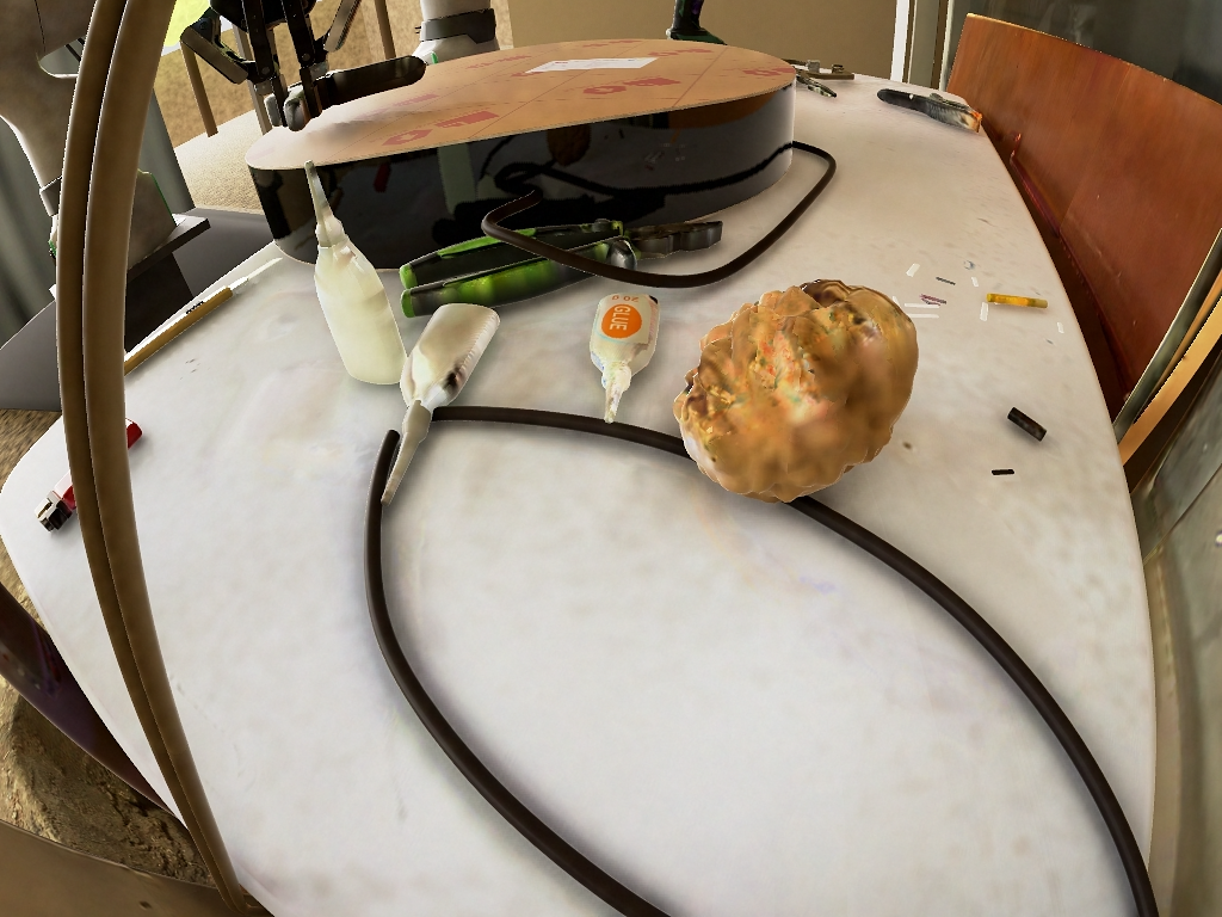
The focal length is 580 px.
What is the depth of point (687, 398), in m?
0.182
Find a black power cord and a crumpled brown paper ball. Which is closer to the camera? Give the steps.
Black power cord: pixel (751, 254), depth: about 29.9 cm
Crumpled brown paper ball: pixel (740, 422), depth: about 16.7 cm
Compare the depths: 16.7 < 29.9
Closer to the camera: crumpled brown paper ball
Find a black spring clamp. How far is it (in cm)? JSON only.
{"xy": [402, 67], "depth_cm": 33.5}
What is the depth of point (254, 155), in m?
0.350
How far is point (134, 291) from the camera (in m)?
0.500
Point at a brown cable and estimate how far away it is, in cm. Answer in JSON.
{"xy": [104, 521], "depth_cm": 4.3}
